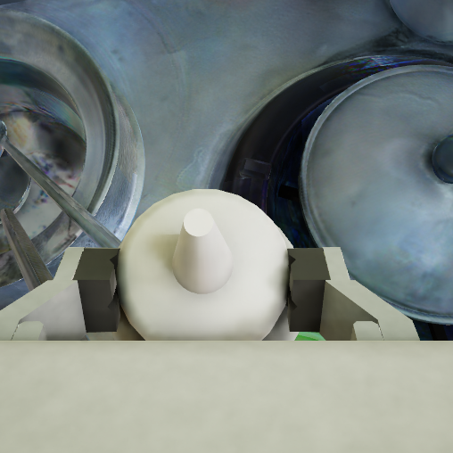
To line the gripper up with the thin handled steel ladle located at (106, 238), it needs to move 9.9cm to the left.
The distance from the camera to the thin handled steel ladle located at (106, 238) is 51.4cm.
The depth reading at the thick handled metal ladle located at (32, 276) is 48.2cm.
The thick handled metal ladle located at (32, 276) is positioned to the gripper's left.
